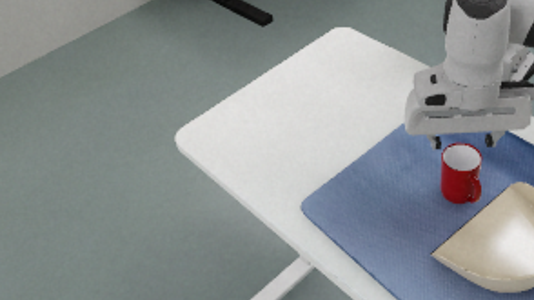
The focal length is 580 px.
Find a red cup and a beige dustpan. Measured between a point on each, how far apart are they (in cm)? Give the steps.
Red cup: at (458, 159), depth ~ 106.7 cm
Beige dustpan: at (529, 226), depth ~ 100.6 cm
Offset across the image ~ 15.5 cm
Depth offset = 106.7 - 100.6 = 6.1 cm
Total distance = sqrt(offset across the image**2 + depth offset**2) = sqrt(15.5**2 + 6.1**2) = 16.7 cm
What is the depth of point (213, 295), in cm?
180.0
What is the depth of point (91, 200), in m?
2.14
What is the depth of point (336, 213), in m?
1.07
